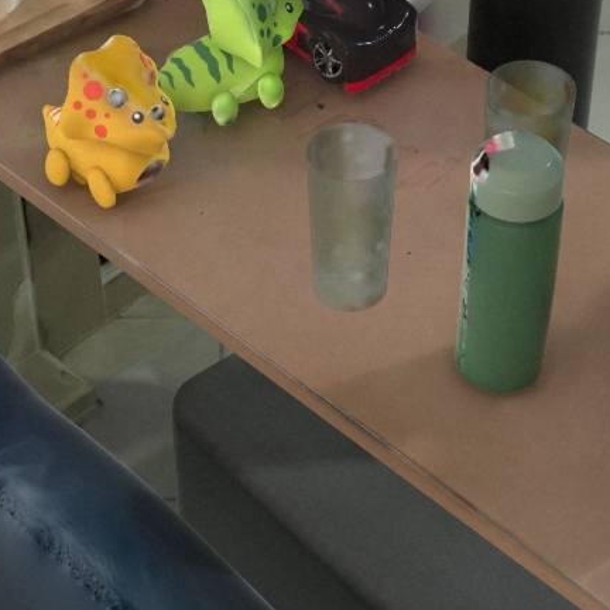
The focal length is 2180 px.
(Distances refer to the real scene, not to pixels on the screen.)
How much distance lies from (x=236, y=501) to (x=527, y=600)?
0.37 meters

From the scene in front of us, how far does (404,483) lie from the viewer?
2.48 metres

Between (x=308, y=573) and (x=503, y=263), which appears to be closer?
(x=503, y=263)

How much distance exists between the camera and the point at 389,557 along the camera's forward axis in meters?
2.41

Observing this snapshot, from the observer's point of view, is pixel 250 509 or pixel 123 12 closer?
pixel 123 12

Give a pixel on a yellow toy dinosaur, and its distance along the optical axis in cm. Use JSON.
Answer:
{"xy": [88, 137], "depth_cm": 175.3}

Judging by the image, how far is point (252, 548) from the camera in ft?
8.38

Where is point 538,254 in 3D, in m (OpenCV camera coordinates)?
(0.168, -0.036, 1.572)

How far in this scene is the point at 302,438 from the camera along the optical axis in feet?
8.31

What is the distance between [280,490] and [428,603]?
0.23 meters

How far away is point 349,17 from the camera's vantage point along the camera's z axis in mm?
1894

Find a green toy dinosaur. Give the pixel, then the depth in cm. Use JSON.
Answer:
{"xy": [240, 9], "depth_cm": 180.1}

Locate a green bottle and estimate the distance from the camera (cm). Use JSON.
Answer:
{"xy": [504, 363], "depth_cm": 163.9}

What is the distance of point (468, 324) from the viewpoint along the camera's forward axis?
1.63 m

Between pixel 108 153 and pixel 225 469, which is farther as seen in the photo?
pixel 225 469

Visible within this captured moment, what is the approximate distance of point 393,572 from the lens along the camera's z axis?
2392 mm

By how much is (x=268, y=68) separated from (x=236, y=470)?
748 mm

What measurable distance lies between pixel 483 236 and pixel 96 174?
0.37 metres

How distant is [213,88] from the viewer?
185.4 cm

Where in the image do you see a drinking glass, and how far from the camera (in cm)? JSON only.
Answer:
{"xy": [339, 191], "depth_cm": 163.2}

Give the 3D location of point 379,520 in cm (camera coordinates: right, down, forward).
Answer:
(8.3, 24.1, 244.5)
